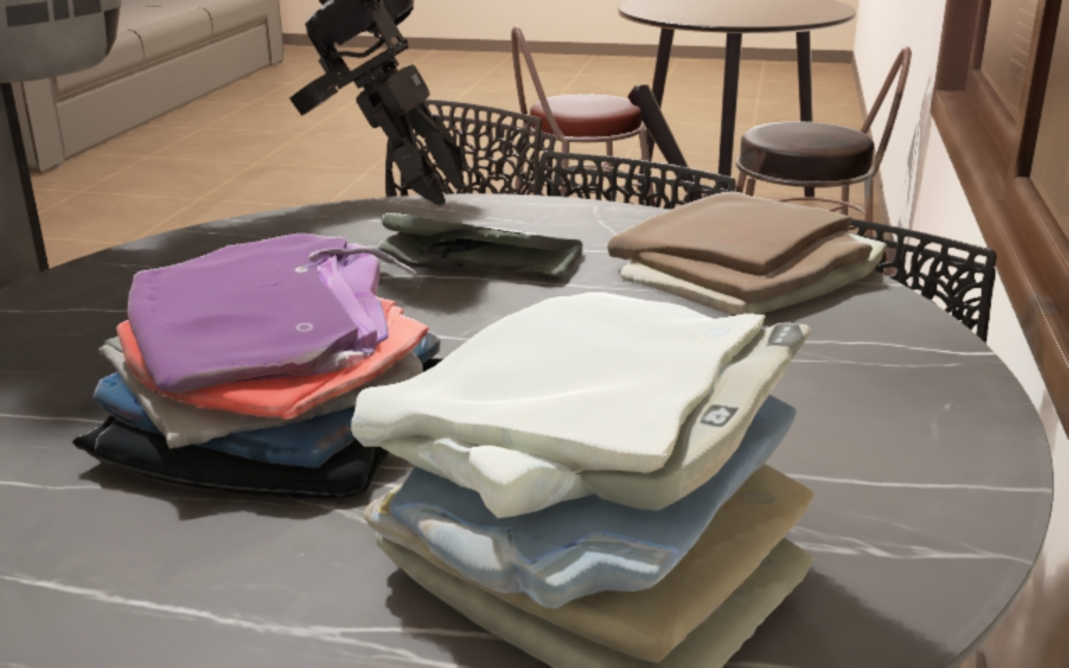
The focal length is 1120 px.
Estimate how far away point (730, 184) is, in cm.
179.6
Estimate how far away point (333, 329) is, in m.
1.063
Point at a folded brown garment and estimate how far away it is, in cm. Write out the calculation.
Position in the image: (678, 245)
Edges: (633, 225), (840, 267)
Size in the image = √((840 − 633)² + (267 − 225)²) = 211 px
True size ≈ 27.6 cm
Depth = focal length × true size / size in the image = 1120 × 27.6 / 211 = 146.5 cm
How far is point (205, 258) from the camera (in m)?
1.188
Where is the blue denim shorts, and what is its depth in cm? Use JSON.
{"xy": [313, 451], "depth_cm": 98.3}
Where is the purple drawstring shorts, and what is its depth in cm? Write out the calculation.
Position in the image: (181, 338)
Edges: (131, 326), (374, 296)
Size in the image = √((374 − 131)² + (326 − 296)²) = 245 px
True size ≈ 23.6 cm
Depth = focal length × true size / size in the image = 1120 × 23.6 / 245 = 107.9 cm
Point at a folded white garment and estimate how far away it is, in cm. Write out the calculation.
Position in the image: (537, 375)
Edges: (353, 413), (769, 394)
Size in the image = √((769 − 353)² + (413 − 394)²) = 416 px
True size ≈ 31.2 cm
Depth = focal length × true size / size in the image = 1120 × 31.2 / 416 = 84.0 cm
